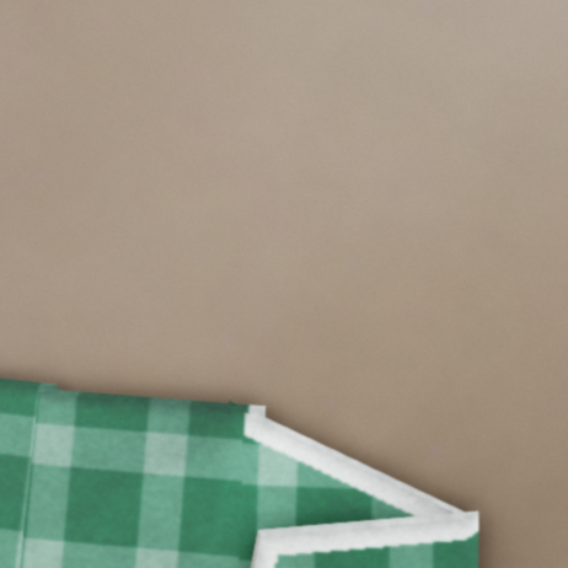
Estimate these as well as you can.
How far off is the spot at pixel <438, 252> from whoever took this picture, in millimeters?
177 mm
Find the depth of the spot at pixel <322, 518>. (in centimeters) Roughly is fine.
17 cm
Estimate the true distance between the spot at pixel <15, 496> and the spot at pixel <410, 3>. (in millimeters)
230 mm
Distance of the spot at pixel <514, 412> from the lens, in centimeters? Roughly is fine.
17 cm
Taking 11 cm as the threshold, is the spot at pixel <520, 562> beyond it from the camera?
Yes
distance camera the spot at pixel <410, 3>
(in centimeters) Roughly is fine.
18 cm
